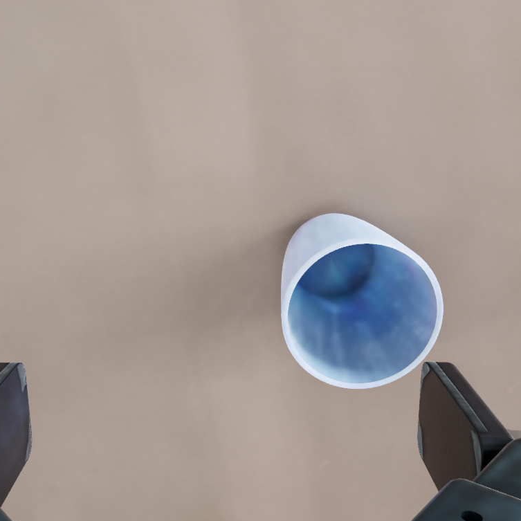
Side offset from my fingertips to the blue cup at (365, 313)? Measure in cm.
right 8.0 cm
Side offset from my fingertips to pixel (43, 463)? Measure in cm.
left 13.2 cm
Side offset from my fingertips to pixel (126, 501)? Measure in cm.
left 7.6 cm
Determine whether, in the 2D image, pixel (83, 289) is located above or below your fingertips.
above
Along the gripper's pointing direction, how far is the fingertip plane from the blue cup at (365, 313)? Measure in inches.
about 9.2 in
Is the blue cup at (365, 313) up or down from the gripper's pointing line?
down
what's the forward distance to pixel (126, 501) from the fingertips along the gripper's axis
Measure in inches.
about 11.0 in
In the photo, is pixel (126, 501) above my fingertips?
no
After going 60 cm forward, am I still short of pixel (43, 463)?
no
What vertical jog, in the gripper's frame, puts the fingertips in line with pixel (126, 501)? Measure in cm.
down 21.3 cm
